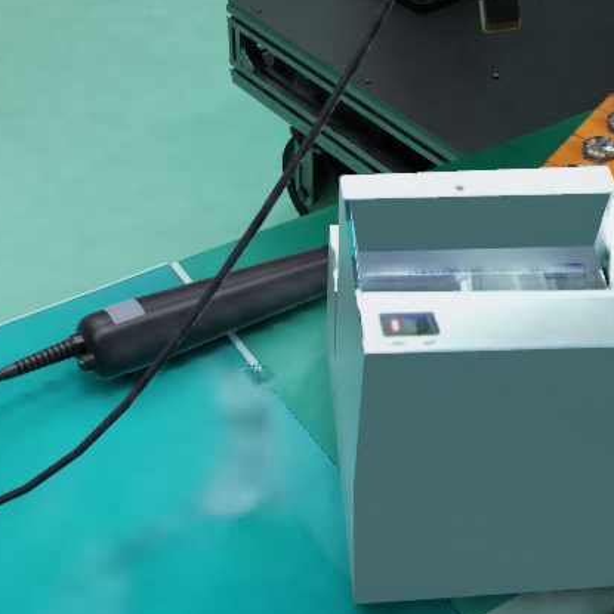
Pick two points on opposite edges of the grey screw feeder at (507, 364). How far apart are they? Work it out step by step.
Actual size ≈ 18.8 cm
Opposite edges: (496, 170), (521, 593)
Apparent size = √((521 − 496)² + (593 − 170)²) = 424 px
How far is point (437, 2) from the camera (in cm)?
168.8
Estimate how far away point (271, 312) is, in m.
0.679
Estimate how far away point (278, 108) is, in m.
1.721
